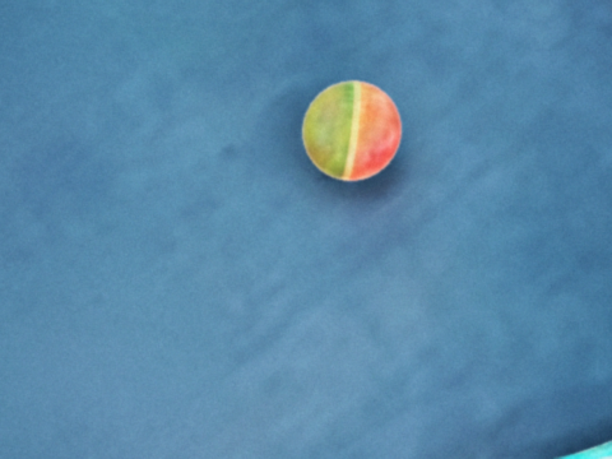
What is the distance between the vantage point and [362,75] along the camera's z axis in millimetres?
294

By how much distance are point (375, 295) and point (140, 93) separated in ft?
0.536

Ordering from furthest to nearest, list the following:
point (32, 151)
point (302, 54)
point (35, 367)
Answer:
1. point (302, 54)
2. point (32, 151)
3. point (35, 367)

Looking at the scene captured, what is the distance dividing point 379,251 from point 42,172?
17.9cm

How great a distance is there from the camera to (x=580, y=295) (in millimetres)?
279

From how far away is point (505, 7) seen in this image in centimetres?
30.9

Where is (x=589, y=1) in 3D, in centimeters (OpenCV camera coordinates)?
(16.2, -13.1, 31.4)

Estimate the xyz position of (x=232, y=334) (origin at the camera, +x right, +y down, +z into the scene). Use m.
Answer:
(-0.036, 0.052, 0.261)

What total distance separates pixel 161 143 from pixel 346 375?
152 millimetres

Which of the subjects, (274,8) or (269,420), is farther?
(274,8)

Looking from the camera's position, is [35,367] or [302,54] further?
[302,54]

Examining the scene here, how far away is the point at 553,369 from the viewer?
27.1 cm

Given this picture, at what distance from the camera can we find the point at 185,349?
258 millimetres

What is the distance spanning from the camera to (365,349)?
0.265 m

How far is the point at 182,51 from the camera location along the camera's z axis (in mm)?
288

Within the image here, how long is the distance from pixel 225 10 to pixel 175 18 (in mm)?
28

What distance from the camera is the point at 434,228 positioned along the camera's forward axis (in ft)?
0.919

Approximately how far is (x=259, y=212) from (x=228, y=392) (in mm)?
91

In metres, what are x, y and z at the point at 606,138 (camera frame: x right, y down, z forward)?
(0.163, -0.050, 0.298)

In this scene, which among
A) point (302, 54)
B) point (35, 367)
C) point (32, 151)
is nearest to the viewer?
point (35, 367)

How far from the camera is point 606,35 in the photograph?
1.018 feet

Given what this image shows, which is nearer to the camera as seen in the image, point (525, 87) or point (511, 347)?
point (511, 347)

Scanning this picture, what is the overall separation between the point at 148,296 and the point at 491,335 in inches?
6.81
